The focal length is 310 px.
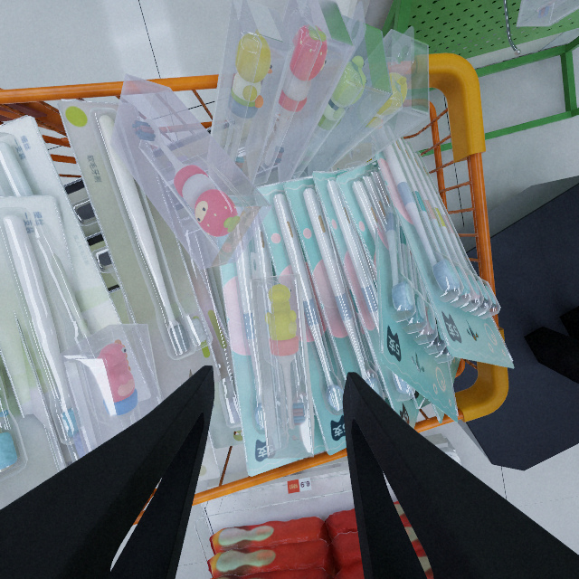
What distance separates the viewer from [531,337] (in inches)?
29.80

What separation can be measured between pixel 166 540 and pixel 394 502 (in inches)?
48.31

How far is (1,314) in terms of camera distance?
21.7cm

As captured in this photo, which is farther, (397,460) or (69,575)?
(397,460)

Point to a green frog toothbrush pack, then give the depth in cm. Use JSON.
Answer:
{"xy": [366, 80], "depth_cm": 18.7}

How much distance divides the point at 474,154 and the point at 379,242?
0.12m

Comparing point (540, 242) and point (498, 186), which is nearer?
point (540, 242)

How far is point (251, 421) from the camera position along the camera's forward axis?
0.865ft

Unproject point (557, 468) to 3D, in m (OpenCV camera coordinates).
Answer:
(0.954, 0.636, 1.106)

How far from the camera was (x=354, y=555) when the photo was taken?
92.2cm

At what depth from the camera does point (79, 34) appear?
3.026ft

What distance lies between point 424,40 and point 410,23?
3.51 inches

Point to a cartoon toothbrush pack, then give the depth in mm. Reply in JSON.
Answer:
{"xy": [279, 402], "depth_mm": 205}

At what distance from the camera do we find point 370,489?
0.09m

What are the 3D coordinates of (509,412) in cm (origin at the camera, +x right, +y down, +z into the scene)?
(57.6, 32.3, 81.2)

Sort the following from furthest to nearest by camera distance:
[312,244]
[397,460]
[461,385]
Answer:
[461,385]
[312,244]
[397,460]

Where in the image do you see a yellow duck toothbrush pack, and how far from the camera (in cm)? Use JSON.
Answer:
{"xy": [263, 69], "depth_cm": 18.6}

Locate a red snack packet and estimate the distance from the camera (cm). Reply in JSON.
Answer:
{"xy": [280, 555], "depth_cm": 97.7}

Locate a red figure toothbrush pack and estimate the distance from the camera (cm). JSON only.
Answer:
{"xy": [318, 68], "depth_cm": 18.4}

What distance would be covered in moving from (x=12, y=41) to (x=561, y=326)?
5.668ft

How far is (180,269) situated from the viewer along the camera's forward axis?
27.1 cm

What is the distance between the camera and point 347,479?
105.4 centimetres
